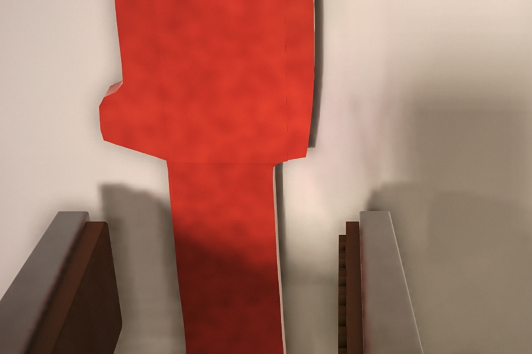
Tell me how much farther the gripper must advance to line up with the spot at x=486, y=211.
around 1.3 centimeters
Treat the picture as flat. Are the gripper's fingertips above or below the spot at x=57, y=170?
below
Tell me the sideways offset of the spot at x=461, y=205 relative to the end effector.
right 3.7 centimeters
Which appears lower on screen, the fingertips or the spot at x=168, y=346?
the spot at x=168, y=346
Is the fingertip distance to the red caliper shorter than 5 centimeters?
yes
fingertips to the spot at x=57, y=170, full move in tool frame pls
left 2.7 centimeters / up 1.1 centimeters / forward 1.3 centimeters
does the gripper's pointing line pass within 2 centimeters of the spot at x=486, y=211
no
